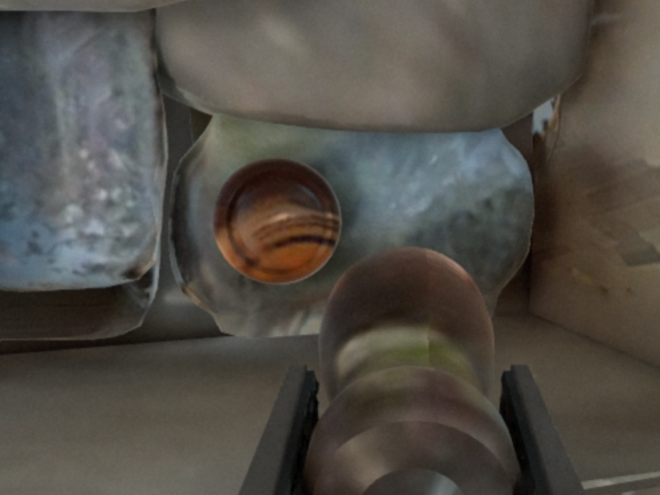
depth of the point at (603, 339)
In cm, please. 42.0 cm
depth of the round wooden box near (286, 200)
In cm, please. 35.2 cm
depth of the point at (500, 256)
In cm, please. 41.4 cm
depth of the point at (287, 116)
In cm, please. 37.8 cm
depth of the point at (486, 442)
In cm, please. 11.7 cm
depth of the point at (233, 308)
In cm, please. 39.4 cm
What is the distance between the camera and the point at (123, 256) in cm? 35.6 cm
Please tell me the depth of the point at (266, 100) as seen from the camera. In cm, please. 36.9 cm
